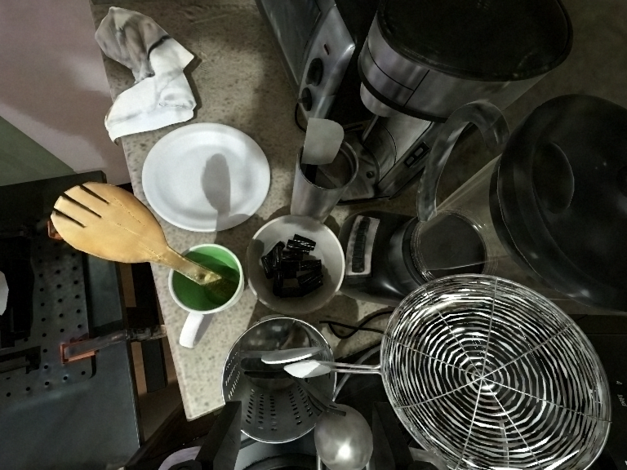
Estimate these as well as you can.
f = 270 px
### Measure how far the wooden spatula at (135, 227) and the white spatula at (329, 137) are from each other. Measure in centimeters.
My estimate is 22.8 cm.

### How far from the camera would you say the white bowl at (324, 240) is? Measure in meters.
Looks like 0.461 m.

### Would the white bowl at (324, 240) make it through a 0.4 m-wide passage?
Yep

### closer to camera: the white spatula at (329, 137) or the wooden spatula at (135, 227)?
Looks like the wooden spatula.

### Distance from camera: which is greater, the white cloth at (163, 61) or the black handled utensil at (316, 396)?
That's the white cloth.

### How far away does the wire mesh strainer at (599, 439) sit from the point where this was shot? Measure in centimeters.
It's about 17.3 cm away.

